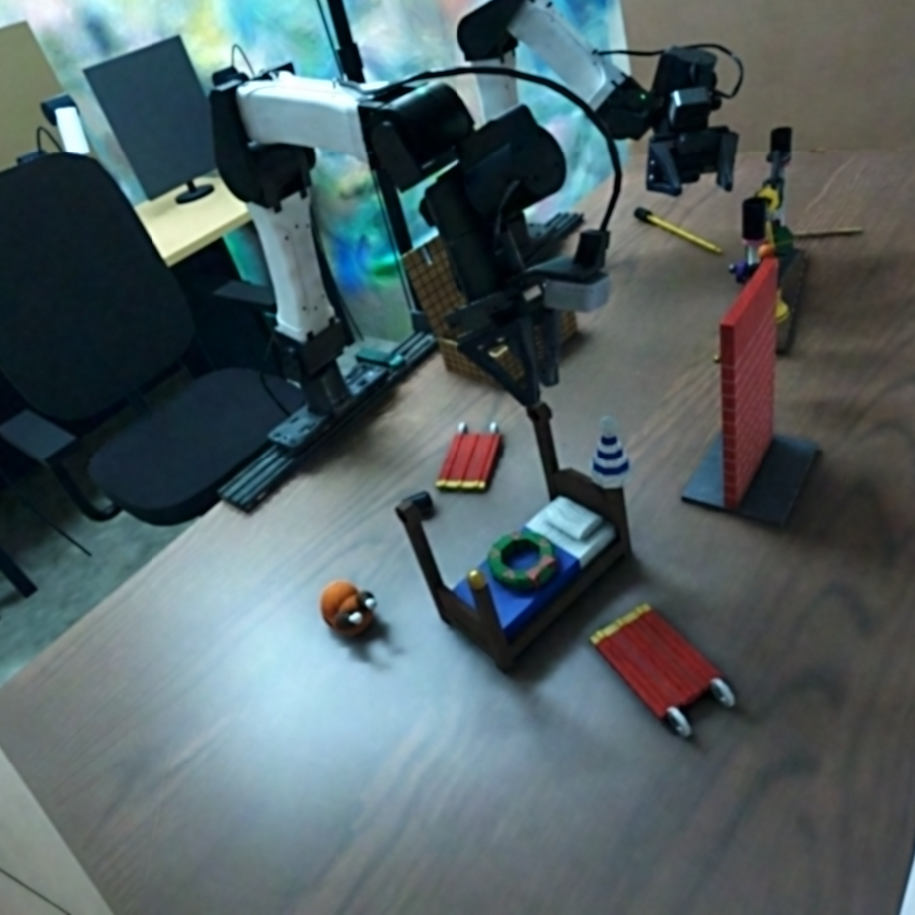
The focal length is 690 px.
Estimate the distance that separates the bed seen at (594, 527) and the nightcap seen at (607, 458). Answer: 3.7 inches.
the wreath how wide Answer: 2.6 inches.
The rounded orange toy width? Answer: 2.2 inches.
